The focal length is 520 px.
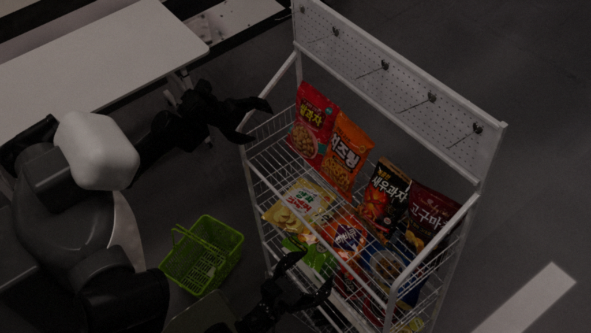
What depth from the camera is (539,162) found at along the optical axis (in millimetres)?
2693

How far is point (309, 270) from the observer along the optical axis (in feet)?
6.63

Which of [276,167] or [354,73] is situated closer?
[354,73]

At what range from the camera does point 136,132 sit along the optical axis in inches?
120.60

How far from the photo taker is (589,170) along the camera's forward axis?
8.644 feet

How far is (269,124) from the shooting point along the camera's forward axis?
3.01 m

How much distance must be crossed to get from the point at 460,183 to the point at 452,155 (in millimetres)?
1542

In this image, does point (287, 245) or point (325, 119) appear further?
point (287, 245)

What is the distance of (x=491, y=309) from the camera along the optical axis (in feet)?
7.36

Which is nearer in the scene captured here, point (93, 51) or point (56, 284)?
point (56, 284)

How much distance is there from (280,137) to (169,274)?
100.3 centimetres

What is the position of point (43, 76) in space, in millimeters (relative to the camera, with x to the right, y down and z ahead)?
(-1197, -429, 2453)

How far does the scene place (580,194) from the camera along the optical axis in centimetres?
255.5

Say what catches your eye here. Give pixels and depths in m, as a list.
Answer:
- green basket (237, 254): 2.412 m
- snack rack (492, 132): 1.050 m
- orange snack bag (342, 147): 1.522 m

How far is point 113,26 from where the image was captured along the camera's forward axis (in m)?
2.64

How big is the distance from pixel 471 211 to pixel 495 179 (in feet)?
5.01

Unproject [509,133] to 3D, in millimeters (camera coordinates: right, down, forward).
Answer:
(1171, -182, 2826)

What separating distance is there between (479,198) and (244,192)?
5.537 feet
